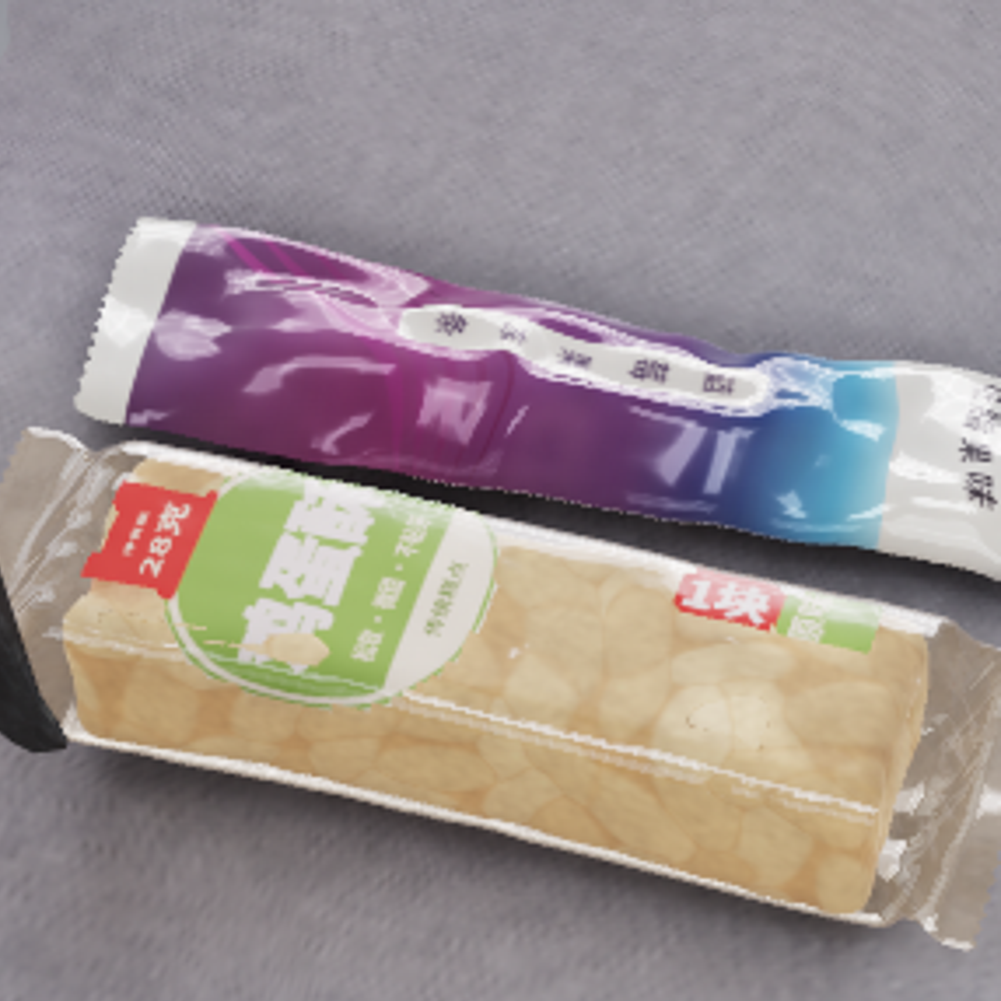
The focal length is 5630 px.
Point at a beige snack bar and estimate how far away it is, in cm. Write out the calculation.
Location: (106, 547)
Edge pixels: (462, 822), (532, 525)
Size in the image = √((532 − 462)² + (822 − 525)²) = 305 px
True size ≈ 4.1 cm
Distance = focal length × true size ÷ size in the image = 5630 × 4.1 ÷ 305 = 75.7 cm
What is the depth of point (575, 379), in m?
0.793
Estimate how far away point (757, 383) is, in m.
0.794
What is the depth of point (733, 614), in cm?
74.3
